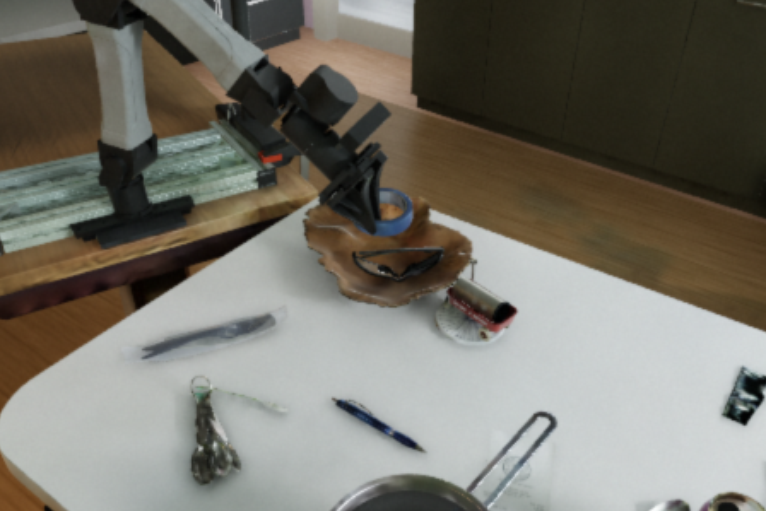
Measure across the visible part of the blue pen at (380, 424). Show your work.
Physical size ≈ 12.9 cm
Endpoints: (339, 400), (427, 452)
Size in the image = sqrt((427 - 339)^2 + (452 - 400)^2) = 102 px
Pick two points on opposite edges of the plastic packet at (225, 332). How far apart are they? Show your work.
Physical size ≈ 22.4 cm
Endpoints: (124, 359), (288, 317)
Size in the image = sqrt((288 - 124)^2 + (359 - 317)^2) = 169 px
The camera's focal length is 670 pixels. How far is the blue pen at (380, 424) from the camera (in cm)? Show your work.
Depth = focal length * physical size / size in the image = 670 * 12.9 / 102 = 84.7 cm
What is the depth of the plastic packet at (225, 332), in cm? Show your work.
Depth = focal length * physical size / size in the image = 670 * 22.4 / 169 = 88.8 cm
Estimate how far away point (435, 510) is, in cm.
65.5
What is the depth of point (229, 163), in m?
1.325
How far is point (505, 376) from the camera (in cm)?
90.0
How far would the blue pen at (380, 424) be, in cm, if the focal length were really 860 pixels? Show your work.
Depth = focal length * physical size / size in the image = 860 * 12.9 / 102 = 108.8 cm
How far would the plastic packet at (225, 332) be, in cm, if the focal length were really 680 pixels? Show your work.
Depth = focal length * physical size / size in the image = 680 * 22.4 / 169 = 90.1 cm
